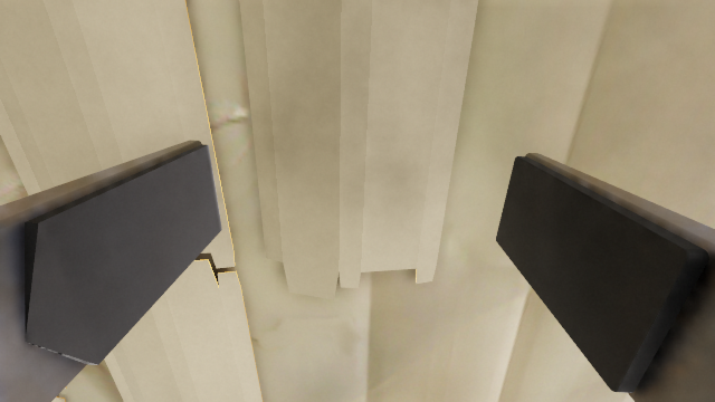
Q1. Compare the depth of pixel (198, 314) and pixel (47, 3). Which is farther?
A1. pixel (198, 314)

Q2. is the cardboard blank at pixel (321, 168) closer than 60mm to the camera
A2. No

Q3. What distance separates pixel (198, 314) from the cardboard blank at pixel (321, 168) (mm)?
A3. 105

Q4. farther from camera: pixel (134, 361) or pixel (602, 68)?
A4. pixel (134, 361)

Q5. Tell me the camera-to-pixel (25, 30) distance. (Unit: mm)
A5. 108

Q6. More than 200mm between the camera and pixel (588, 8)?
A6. No

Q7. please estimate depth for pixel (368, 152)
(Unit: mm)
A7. 117

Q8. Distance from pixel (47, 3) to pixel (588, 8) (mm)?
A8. 184

